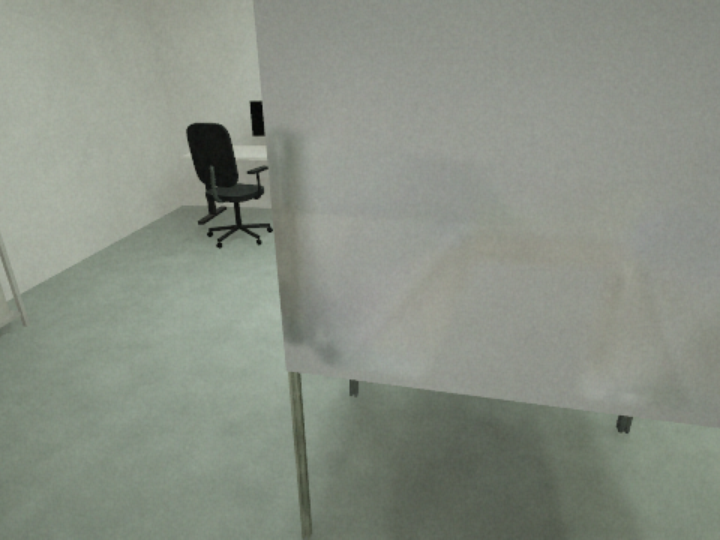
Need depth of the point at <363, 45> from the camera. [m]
1.006
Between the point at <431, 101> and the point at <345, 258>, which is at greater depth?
point at <345, 258>
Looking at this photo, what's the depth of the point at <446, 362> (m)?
1.254
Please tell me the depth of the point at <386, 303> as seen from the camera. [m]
1.223
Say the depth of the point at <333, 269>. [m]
1.214
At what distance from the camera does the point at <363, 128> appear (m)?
1.070
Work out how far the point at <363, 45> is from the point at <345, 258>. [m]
0.491
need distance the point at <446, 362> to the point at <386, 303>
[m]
0.223
